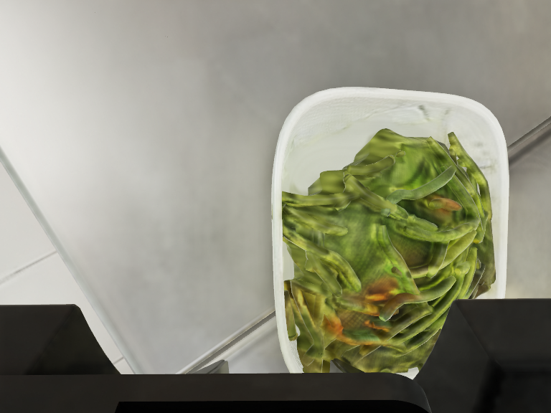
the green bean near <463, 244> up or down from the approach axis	up
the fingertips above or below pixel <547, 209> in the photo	below
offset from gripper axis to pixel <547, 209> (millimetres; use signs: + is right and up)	216, -37
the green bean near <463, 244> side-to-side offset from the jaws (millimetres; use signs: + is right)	92
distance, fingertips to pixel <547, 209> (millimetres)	289
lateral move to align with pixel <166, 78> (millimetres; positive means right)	-57
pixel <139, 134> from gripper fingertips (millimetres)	127
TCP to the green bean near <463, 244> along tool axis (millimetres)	68
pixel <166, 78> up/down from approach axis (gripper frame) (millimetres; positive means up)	83
